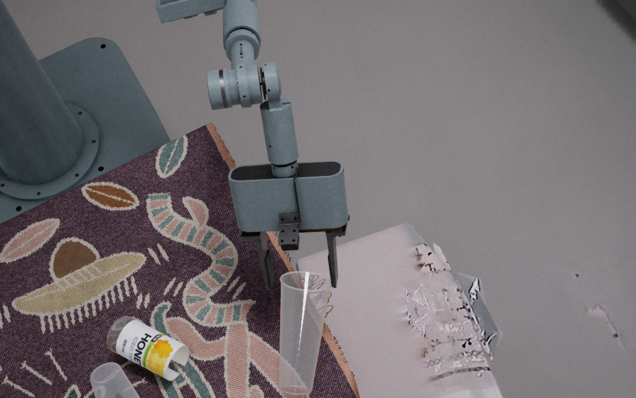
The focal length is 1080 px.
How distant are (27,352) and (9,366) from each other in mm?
34

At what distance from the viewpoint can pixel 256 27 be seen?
60.40 inches

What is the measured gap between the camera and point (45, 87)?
2119 millimetres

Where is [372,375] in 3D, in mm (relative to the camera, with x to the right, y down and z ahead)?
(95, 310, 1902)

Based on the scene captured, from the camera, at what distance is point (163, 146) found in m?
1.868

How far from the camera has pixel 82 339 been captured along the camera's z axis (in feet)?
5.570

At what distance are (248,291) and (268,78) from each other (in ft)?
1.412

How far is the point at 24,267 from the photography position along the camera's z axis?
1.778 meters

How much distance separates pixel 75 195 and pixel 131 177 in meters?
0.099

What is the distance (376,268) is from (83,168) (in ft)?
2.239

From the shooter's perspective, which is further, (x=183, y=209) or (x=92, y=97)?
(x=92, y=97)

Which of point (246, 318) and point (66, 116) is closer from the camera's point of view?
point (246, 318)

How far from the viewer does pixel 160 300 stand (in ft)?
5.627

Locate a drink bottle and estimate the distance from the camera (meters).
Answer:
(144,347), 1.614 meters

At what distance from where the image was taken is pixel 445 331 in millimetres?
1928

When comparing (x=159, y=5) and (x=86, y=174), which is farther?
(x=86, y=174)

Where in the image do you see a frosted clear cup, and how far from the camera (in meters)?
(308, 292), 1.610 meters

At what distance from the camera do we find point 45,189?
225.7 cm

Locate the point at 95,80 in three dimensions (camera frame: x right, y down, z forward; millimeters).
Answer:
(-493, -262, 2404)
